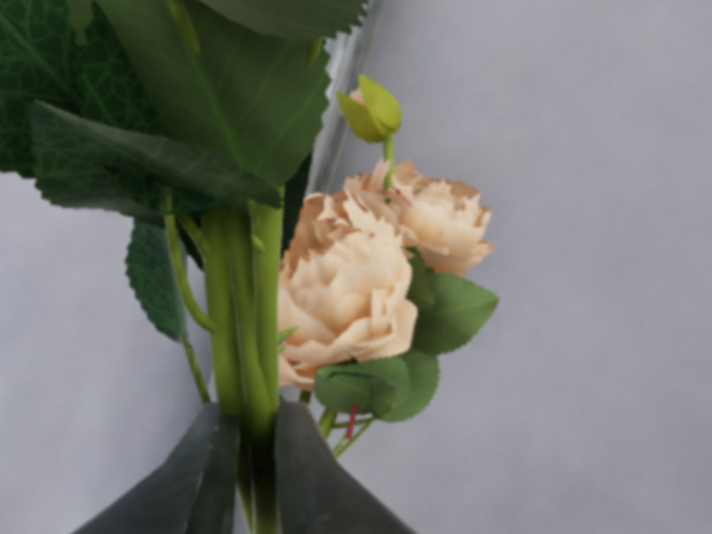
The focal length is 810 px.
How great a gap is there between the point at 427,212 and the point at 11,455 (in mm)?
246

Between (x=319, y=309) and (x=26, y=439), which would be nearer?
(x=319, y=309)

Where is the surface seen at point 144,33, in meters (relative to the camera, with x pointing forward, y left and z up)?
(0.096, 0.026, 0.028)

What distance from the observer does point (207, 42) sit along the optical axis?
0.10 metres

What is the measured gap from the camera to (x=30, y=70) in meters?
0.10

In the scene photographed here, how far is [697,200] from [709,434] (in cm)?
11.0

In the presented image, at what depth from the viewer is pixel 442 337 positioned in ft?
1.03

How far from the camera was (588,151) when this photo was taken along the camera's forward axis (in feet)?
1.24

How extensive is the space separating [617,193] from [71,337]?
26.8cm

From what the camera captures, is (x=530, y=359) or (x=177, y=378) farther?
(x=177, y=378)

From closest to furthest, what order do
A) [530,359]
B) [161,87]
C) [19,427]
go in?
1. [161,87]
2. [19,427]
3. [530,359]

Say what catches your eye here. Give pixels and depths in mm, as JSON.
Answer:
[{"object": "peach flower", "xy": [359, 337], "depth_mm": 282}]

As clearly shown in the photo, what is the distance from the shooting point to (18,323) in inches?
13.89

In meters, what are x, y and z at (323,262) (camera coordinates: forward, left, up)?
(0.276, 0.012, 0.002)

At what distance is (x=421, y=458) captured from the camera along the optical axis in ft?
1.59

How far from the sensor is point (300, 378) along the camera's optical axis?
0.921ft

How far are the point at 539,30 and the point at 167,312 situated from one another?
0.28 m

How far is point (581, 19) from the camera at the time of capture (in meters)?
0.36
